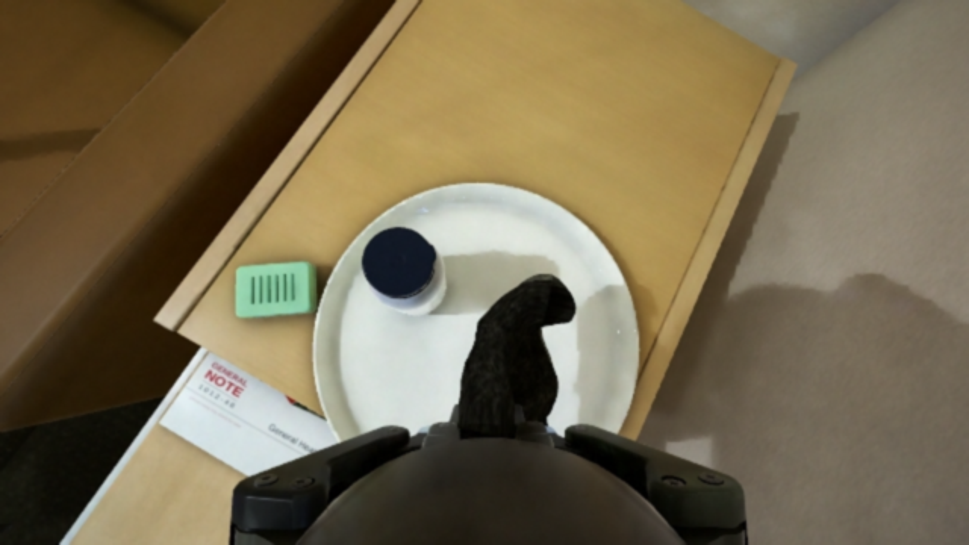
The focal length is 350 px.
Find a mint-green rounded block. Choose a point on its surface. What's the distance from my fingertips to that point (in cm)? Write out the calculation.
Where the fingertips would meet: pixel (486, 425), depth ~ 18.2 cm
Mint-green rounded block: pixel (255, 292), depth ~ 27.6 cm
Forward = object depth - fingertip depth = 27.6 - 18.2 = 9.4 cm
Right of the fingertips ~ -18.2 cm
Down from the fingertips ~ -6.3 cm
Total distance = sqrt(forward**2 + right**2 + down**2) = sqrt(9.4**2 + (-18.2)**2 + (-6.3)**2) = 21.4 cm
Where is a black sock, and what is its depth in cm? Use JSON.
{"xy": [530, 306], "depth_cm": 17.4}
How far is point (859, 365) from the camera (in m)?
0.264
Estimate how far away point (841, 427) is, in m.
0.253
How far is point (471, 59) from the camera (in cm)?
34.8
